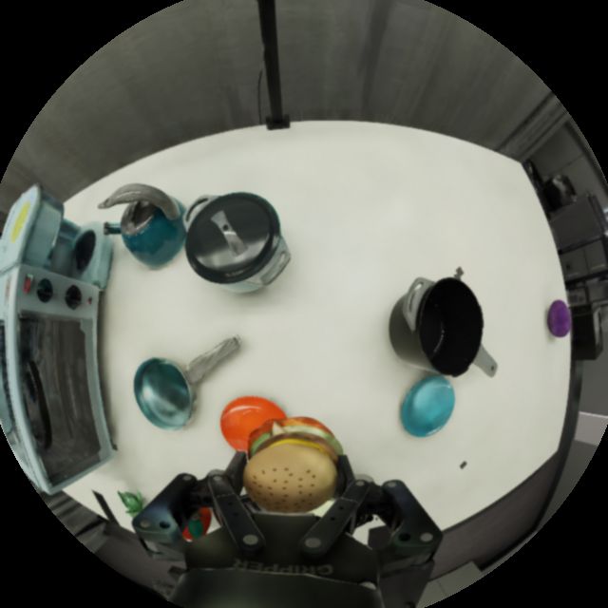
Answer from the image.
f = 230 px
the teal plate @ (x=418, y=408) depth (from camera) ... 285 mm
the teal kettle @ (x=168, y=212) distance from viewpoint ... 257 mm
the purple egg-shaped toy @ (x=559, y=308) depth ... 264 mm
